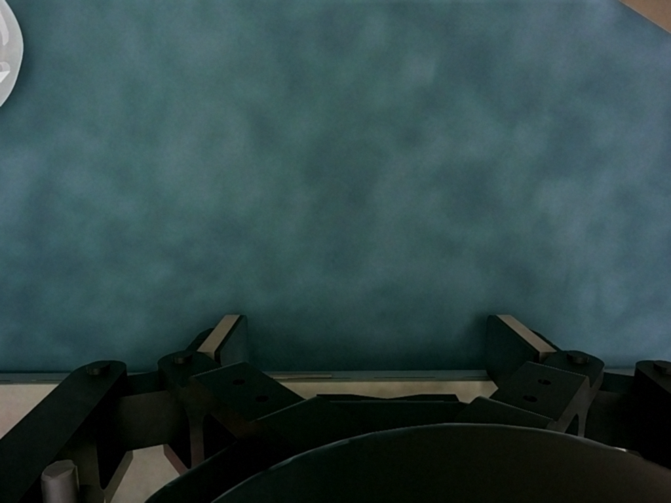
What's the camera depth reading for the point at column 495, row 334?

Approximately 14.9 centimeters

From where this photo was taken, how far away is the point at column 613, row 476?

Approximately 3.1 centimeters

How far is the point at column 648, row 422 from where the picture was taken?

Approximately 10.4 centimeters

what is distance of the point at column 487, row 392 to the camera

Approximately 15.2 centimeters

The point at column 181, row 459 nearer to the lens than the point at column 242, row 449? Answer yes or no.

No

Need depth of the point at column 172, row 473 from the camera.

Approximately 15.3 centimeters

